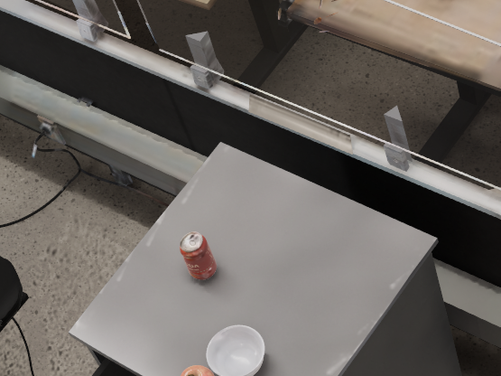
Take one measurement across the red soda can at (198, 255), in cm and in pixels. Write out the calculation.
True span ~ 6.4 cm
Edge pixels: (185, 261), (211, 250)
Apparent span = sqrt((211 - 185)**2 + (261 - 250)**2) = 28 px
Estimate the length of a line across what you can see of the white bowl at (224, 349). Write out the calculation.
True span ~ 12.6 cm
Edge pixels: (206, 353), (264, 353)
Apparent span = 264 - 206 = 58 px
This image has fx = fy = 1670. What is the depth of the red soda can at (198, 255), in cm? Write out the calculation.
Distance = focal length * true span / apparent span = 1670 * 6.4 / 28 = 381.7 cm
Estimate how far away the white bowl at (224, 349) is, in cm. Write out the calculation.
Distance = focal length * true span / apparent span = 1670 * 12.6 / 58 = 362.8 cm
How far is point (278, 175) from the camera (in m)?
3.917
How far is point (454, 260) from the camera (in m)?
4.182
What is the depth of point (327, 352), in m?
3.632
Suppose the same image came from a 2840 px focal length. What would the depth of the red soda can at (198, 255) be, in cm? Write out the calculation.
Distance = focal length * true span / apparent span = 2840 * 6.4 / 28 = 649.1 cm
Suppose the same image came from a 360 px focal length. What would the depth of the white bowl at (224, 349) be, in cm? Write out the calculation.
Distance = focal length * true span / apparent span = 360 * 12.6 / 58 = 78.2 cm
